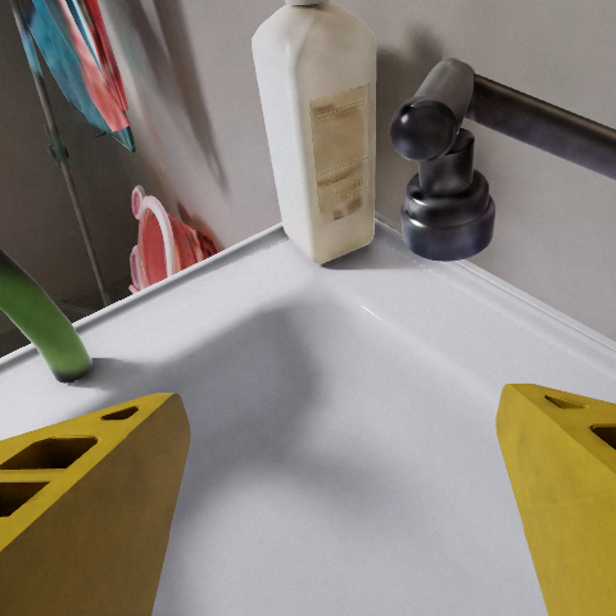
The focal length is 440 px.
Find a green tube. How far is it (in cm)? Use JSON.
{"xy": [49, 334], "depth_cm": 34.3}
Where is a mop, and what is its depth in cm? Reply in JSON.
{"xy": [57, 150], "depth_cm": 108.2}
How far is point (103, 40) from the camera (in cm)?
67.5
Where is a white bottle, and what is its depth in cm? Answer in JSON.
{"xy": [327, 78], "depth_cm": 34.0}
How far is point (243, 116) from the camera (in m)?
0.667
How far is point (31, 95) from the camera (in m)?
1.282
